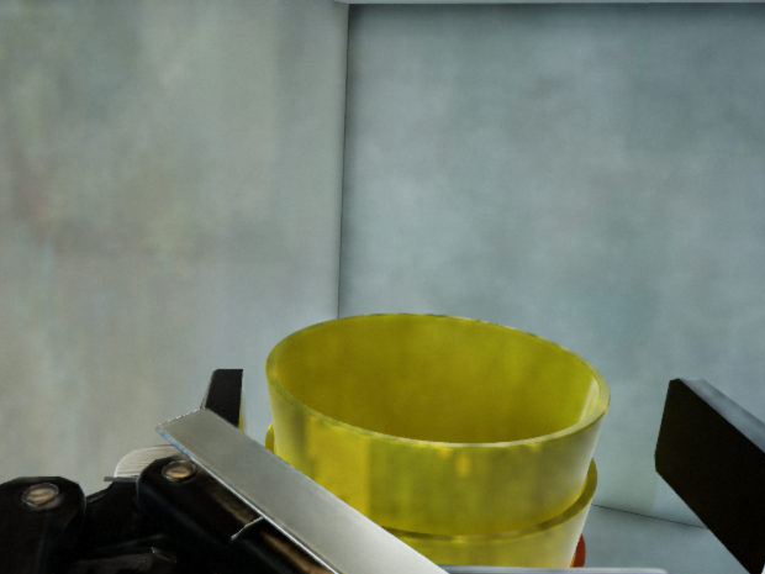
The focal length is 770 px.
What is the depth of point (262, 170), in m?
0.29
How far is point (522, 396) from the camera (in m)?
0.20
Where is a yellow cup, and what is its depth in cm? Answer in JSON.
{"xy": [388, 453], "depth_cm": 14.5}
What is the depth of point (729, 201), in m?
0.32
